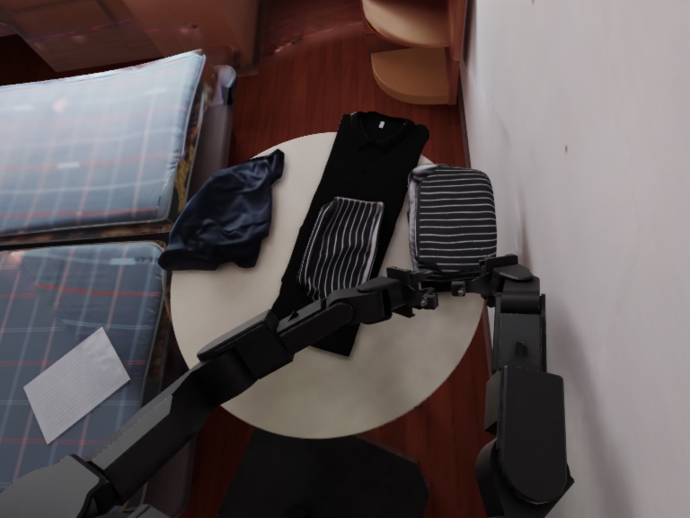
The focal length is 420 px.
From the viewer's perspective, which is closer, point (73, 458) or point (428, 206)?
point (73, 458)

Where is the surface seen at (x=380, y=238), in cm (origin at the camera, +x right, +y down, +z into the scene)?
(8.9, -5.1, 106.1)

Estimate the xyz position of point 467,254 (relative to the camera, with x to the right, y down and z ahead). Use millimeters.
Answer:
(275, -11, 951)

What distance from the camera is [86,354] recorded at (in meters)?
1.321

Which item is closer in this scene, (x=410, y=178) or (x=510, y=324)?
(x=510, y=324)

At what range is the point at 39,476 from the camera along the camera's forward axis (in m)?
0.582

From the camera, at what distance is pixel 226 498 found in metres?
1.391

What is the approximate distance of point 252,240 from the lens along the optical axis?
43.76 inches

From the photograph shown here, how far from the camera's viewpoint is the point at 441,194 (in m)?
1.017

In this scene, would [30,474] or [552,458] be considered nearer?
[552,458]

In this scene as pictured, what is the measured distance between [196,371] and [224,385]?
0.059 m

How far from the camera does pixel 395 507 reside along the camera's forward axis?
1296mm

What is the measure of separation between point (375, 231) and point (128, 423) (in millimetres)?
647

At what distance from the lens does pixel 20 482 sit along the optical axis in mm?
572

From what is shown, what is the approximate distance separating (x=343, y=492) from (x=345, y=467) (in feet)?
0.236

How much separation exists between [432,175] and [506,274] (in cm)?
37.3

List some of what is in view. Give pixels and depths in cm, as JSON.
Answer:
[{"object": "crumpled navy blue garment", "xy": [209, 235], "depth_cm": 111.1}, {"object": "white paper sheet", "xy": [66, 405], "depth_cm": 127.5}, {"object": "folded striped garment", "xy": [349, 248], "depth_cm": 103.8}]

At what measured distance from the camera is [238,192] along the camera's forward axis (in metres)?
1.180
